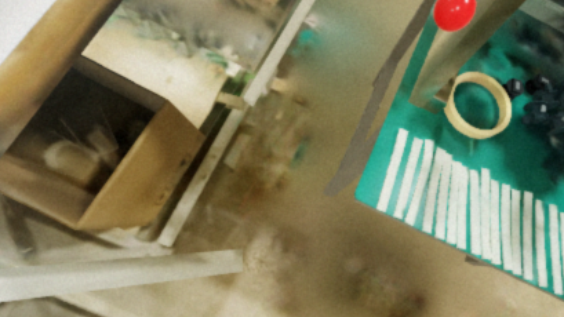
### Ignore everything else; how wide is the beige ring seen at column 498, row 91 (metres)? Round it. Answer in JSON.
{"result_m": 0.10}

